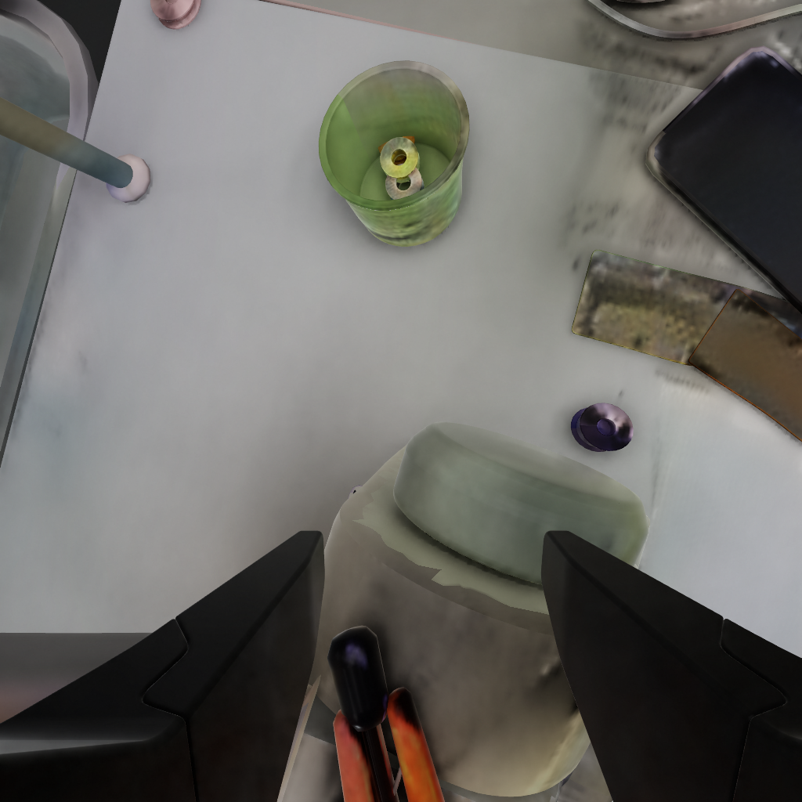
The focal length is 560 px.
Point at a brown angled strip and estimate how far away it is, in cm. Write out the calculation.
Pixel: (658, 321)
Opposite edges: (678, 363), (701, 276)
Apparent size = √((701 - 678)² + (363 - 276)²) = 90 px
True size ≈ 5.0 cm
Depth = focal length · true size / apparent size = 560 · 5.0 / 90 = 31.1 cm
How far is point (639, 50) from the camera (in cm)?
31.9
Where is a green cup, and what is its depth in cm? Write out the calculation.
Pixel: (442, 111)
Opposite edges: (318, 142), (462, 160)
Apparent size = √((462 - 318)² + (160 - 142)²) = 145 px
True size ≈ 8.0 cm
Depth = focal length · true size / apparent size = 560 · 8.0 / 145 = 30.9 cm
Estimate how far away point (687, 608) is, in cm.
6.9
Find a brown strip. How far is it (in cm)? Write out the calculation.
Pixel: (756, 348)
Opposite edges: (744, 399), (792, 331)
Apparent size = √((792 - 744)² + (399 - 331)²) = 83 px
True size ≈ 4.4 cm
Depth = focal length · true size / apparent size = 560 · 4.4 / 83 = 29.7 cm
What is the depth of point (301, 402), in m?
0.37
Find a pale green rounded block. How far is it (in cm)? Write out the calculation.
Pixel: (460, 485)
Opposite edges: (399, 466), (639, 552)
Apparent size = √((639 - 399)² + (552 - 466)²) = 255 px
True size ≈ 7.3 cm
Depth = focal length · true size / apparent size = 560 · 7.3 / 255 = 16.0 cm
